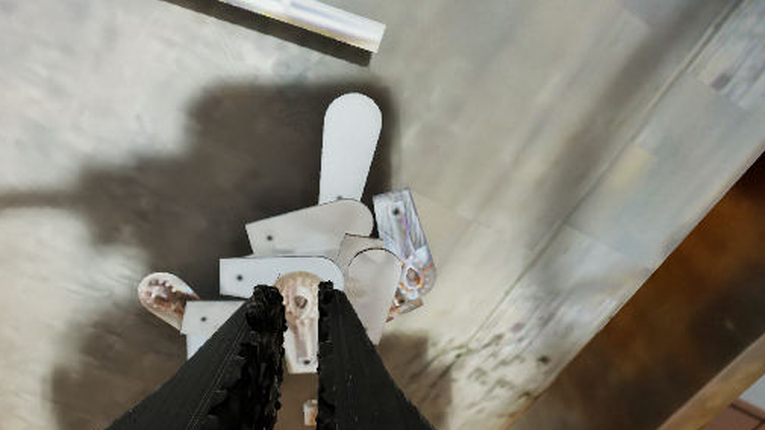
Quick one: depth of the long shiny metal strip? Spell it out.
Seventy-six millimetres.
In the wrist camera, up or down from the end effector centerline, how far is the long shiny metal strip? Spell it out.
Up: fifty-seven millimetres.
What lateral offset separates the long shiny metal strip from the gripper's fingertips? Spell it out.
Left: two millimetres.
